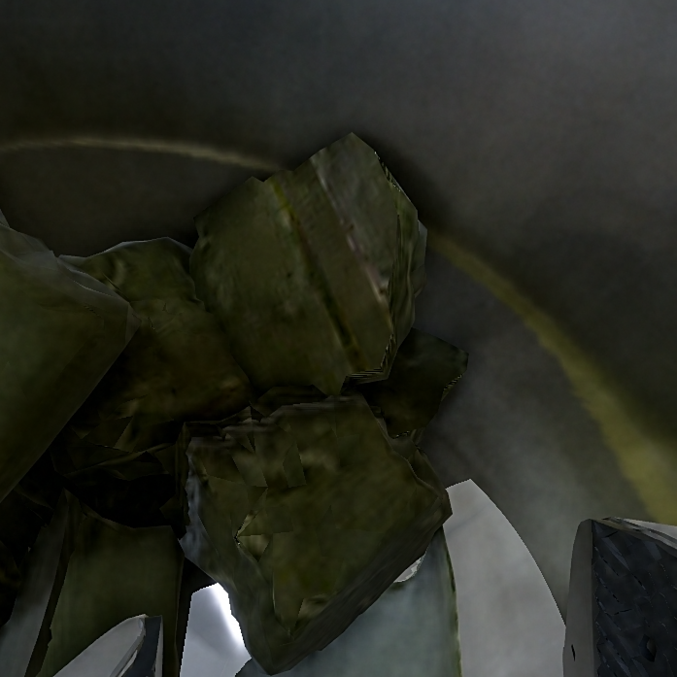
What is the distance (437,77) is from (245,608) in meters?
0.096

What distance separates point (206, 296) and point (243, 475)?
44 mm

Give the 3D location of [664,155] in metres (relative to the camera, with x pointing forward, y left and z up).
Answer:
(0.061, -0.045, 0.025)

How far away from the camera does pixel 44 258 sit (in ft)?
0.206

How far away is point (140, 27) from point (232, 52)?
0.015m

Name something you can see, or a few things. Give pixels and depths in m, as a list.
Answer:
- dark green chunks [271,246]: 0.091 m

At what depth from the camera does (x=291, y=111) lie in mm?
82

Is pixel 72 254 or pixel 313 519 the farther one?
pixel 72 254

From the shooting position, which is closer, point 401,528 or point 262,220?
point 401,528

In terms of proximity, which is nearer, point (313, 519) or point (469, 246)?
point (313, 519)

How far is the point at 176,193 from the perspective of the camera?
0.100 m

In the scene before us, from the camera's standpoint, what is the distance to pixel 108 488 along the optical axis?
3.57 inches

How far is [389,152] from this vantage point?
0.084m

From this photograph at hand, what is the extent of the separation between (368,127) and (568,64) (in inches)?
1.32

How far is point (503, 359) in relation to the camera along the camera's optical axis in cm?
10.9

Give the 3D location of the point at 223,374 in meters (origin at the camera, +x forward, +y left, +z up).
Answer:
(0.091, 0.024, -0.008)

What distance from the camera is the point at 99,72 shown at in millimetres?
76

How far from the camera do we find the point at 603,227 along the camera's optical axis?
7.2 centimetres
